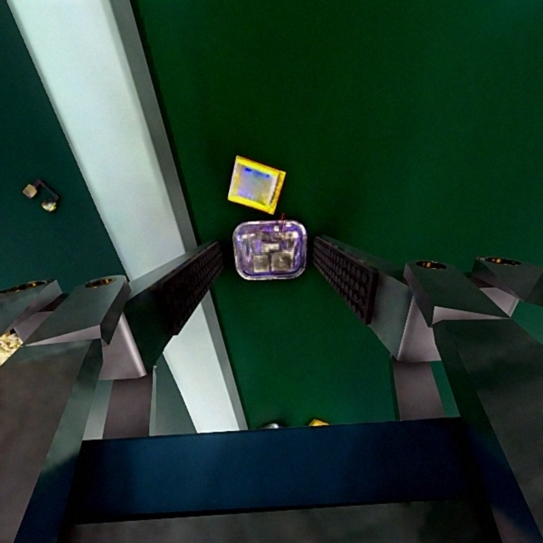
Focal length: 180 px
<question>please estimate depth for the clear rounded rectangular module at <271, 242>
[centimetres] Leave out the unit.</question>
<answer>12.4</answer>
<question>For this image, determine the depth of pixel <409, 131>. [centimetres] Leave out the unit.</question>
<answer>11.1</answer>
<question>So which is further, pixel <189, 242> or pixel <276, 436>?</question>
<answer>pixel <189, 242></answer>
